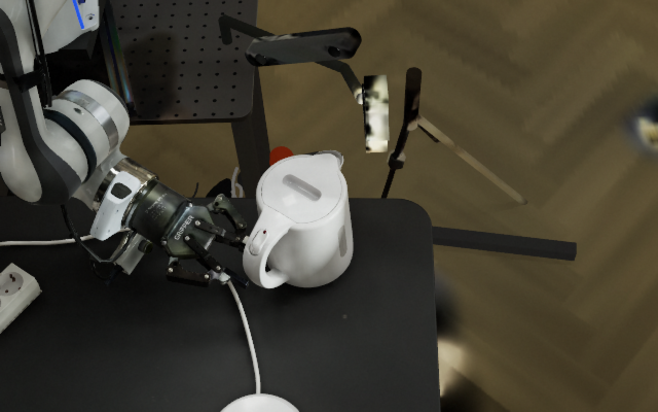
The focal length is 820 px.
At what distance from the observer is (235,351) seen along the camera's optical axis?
114.3 cm

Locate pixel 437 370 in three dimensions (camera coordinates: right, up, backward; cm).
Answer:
(14.7, -22.2, -111.7)

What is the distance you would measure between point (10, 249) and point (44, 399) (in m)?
0.261

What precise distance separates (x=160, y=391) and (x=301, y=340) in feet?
0.665

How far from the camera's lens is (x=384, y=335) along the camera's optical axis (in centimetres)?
115.0

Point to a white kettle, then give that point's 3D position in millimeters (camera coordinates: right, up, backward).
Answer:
[313,227], at (-21, -27, -1071)

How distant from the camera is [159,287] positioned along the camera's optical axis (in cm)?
120.6

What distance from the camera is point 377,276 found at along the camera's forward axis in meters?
1.205

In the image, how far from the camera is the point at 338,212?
42.64 inches

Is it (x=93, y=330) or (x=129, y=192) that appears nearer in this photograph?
(x=129, y=192)

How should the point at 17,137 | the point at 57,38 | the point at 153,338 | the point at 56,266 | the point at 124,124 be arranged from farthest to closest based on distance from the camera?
the point at 57,38 → the point at 56,266 → the point at 153,338 → the point at 124,124 → the point at 17,137

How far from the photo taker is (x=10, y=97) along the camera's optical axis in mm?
903

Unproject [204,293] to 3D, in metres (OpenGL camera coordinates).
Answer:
(-0.182, -0.126, -1.199)

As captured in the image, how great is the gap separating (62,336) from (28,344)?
4.7 centimetres

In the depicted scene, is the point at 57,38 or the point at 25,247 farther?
the point at 57,38

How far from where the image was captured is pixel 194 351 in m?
1.145

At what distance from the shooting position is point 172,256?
109.4 cm

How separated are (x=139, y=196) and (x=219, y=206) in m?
0.108
